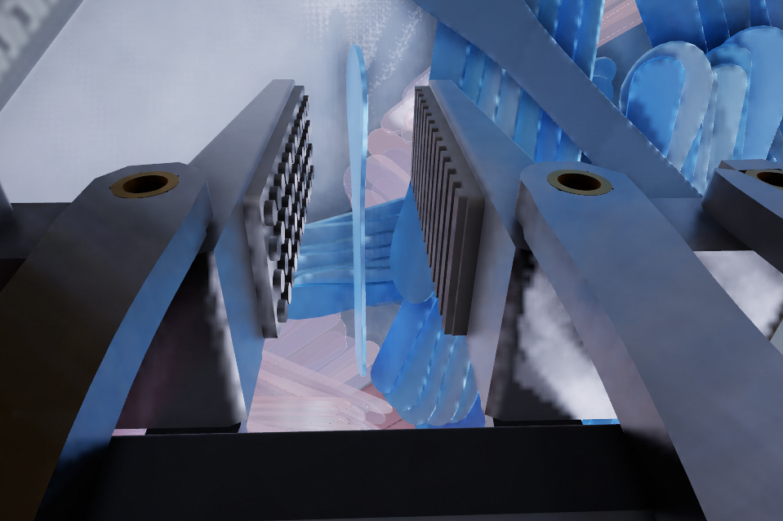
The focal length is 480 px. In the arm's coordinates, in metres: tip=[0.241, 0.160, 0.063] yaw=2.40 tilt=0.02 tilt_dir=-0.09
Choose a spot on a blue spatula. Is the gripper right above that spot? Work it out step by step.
Blue spatula: pixel (357, 111)
Going straight down, the gripper lands at: (363, 96)
Gap right in the picture ≈ -0.002 m
Gap up in the picture ≈ -0.006 m
Picture right, in the arm's axes = (cos(yaw), sin(yaw)) = (cos(2.40), sin(2.40)) = (-0.737, 0.675)
Picture up, in the arm's axes = (-sin(yaw), cos(yaw)) = (-0.675, -0.737)
Move = gap right · picture right + gap up · picture up = -0.002 · (-0.737, 0.675) + (-0.006) · (-0.675, -0.737) = (0.006, 0.003) m
Target = tip + move = (0.241, 0.160) + (0.006, 0.003) = (0.247, 0.163) m
Length of the move = √(0.006² + 0.003²) = 0.007 m
Lined up (within 0.02 m)? 0.007 < 0.02, so yes
